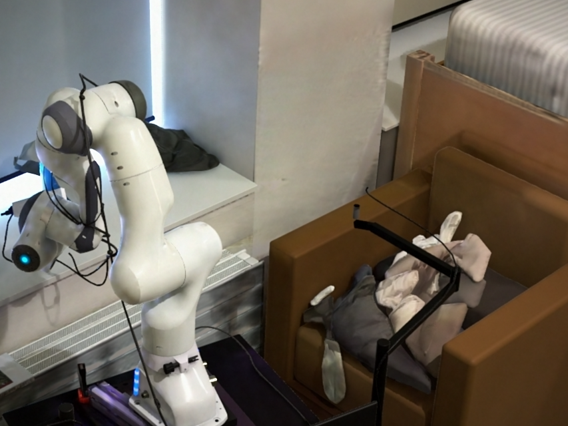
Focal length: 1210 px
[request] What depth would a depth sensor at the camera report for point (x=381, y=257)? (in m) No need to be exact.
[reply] 3.6 metres
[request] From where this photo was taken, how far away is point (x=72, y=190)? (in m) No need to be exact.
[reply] 3.1 metres
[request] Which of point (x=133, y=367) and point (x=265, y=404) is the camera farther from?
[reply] point (x=133, y=367)
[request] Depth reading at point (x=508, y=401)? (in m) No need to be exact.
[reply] 3.2 metres
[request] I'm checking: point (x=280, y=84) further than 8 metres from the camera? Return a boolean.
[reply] false
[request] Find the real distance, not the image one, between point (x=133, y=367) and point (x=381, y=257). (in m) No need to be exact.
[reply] 0.8 metres
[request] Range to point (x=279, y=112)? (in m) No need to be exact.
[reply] 3.4 metres
